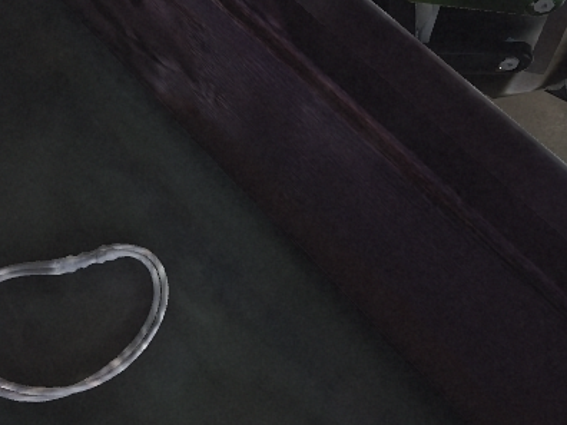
nearest pick (the spot at x=560, y=374, the spot at x=198, y=387):
The spot at x=560, y=374
distance from camera to the spot at x=447, y=339:
146 millimeters
the spot at x=232, y=135 depth estimate:
162 millimeters
the spot at x=145, y=374 depth (from camera):
153 millimeters
the spot at x=196, y=185 depth from viewpoint:
179 millimeters
the spot at x=554, y=13 observed depth:
159 millimeters
true distance the spot at x=560, y=374 to the spot at x=447, y=339:
29 millimeters
